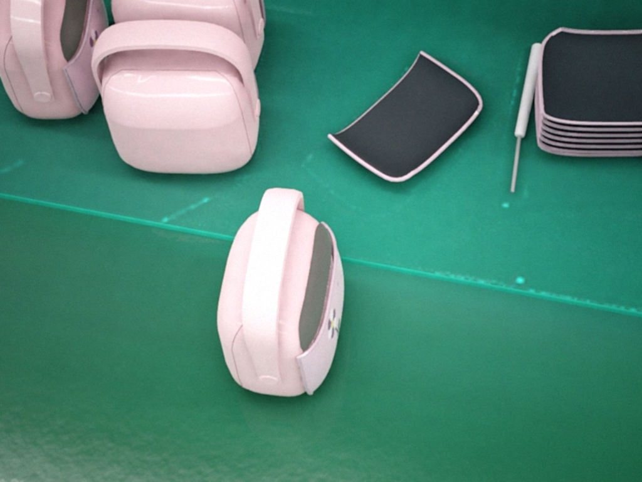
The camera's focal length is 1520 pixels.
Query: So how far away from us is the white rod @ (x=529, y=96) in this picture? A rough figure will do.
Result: Estimated at 110 centimetres.
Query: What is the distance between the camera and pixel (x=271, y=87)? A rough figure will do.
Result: About 113 centimetres.
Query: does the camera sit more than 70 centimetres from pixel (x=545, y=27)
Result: yes
